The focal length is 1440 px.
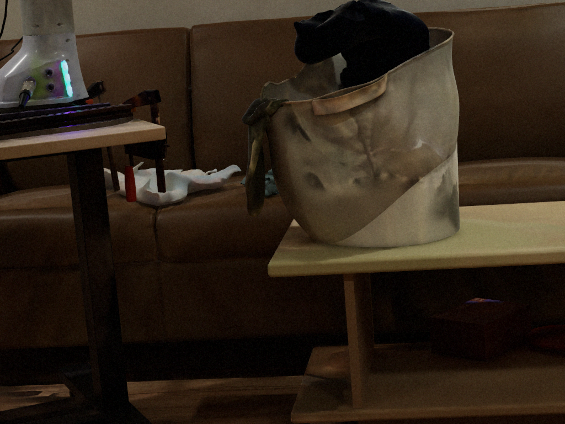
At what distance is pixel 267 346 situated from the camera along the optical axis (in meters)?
3.873

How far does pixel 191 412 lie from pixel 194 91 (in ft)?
3.523

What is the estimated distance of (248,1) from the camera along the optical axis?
4202mm

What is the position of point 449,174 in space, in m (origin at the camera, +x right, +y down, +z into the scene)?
(0.341, -0.077, 2.933)

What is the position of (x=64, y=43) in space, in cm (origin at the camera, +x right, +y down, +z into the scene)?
(-45.7, -35.4, 301.3)

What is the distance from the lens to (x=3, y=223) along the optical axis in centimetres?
360.1

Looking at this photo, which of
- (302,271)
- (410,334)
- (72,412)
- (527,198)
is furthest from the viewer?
(410,334)

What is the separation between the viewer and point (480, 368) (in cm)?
311.3

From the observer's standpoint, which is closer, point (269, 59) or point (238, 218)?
point (238, 218)

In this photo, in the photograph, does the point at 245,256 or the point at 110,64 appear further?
the point at 110,64

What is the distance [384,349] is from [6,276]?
0.994 meters

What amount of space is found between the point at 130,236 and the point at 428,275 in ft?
2.433

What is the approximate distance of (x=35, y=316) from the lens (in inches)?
143.06

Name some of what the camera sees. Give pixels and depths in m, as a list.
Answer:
- dark maroon carton (458, 330): 3.191 m
- grey fabric laundry basket (406, 171): 2.859 m
- dark olive cloth (266, 109): 2.794 m

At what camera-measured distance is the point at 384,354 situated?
10.743 ft

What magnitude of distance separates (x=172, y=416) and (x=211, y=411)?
3.66 inches

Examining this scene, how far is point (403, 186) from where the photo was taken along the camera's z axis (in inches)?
112.95

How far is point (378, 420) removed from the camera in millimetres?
2992
